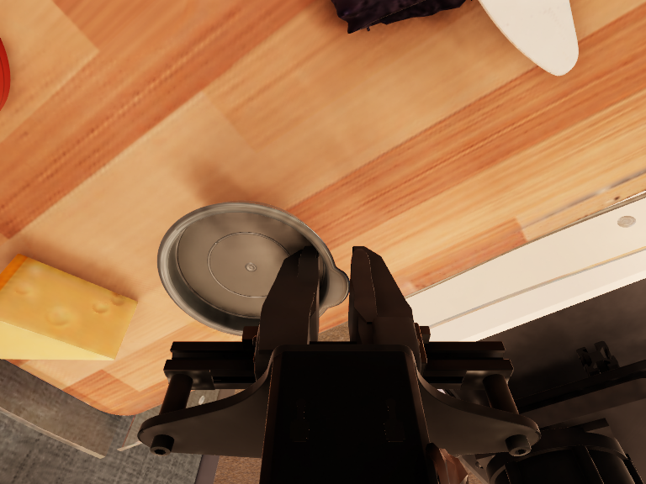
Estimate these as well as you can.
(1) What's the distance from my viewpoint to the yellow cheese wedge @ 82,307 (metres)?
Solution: 0.199 m.
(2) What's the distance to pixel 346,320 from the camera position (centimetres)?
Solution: 22.8 cm.
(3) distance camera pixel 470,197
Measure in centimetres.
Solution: 18.0 cm.
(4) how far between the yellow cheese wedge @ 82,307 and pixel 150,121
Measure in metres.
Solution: 0.100 m.
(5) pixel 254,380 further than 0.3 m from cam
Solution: Nope.
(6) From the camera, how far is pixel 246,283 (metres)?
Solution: 0.162 m.
